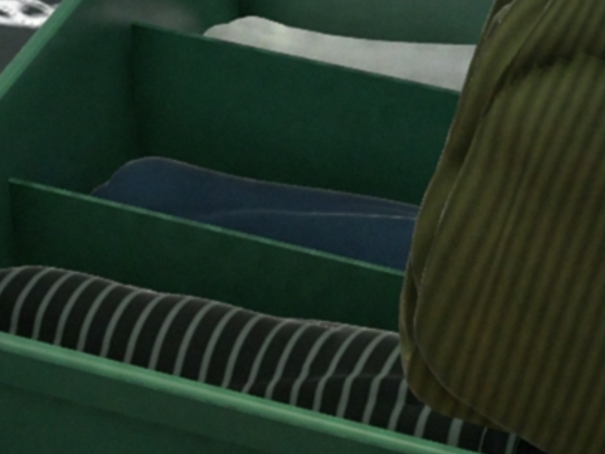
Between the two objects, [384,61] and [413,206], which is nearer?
[413,206]

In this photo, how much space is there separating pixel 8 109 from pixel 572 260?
0.206 metres

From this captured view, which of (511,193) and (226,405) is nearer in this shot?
(511,193)

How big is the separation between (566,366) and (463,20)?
0.920ft

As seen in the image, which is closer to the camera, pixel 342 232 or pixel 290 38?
pixel 342 232

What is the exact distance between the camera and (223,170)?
55.9 cm

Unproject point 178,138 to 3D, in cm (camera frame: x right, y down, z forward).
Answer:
(-2.4, -1.8, 55.8)

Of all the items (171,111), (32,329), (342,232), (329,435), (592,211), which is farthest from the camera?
(171,111)

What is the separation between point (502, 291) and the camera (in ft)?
1.025

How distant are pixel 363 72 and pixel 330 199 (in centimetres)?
2.7

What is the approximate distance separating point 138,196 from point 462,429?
0.347 ft

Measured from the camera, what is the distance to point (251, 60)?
0.543 m

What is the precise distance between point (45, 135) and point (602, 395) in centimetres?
21.5

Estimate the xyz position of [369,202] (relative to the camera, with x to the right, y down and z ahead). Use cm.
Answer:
(1.2, -0.5, 52.6)

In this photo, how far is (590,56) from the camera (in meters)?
0.303

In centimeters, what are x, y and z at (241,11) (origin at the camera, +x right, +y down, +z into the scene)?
(-1.3, -4.6, 60.8)

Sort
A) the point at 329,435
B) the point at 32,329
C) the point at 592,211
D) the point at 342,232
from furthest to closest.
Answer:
the point at 342,232, the point at 32,329, the point at 329,435, the point at 592,211

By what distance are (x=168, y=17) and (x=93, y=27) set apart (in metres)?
0.040

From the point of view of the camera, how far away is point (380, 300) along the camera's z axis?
19.23 inches

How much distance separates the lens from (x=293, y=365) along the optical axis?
457mm

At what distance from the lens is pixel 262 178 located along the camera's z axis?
1.828 feet

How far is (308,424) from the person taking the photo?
1.389ft

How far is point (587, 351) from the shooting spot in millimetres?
315
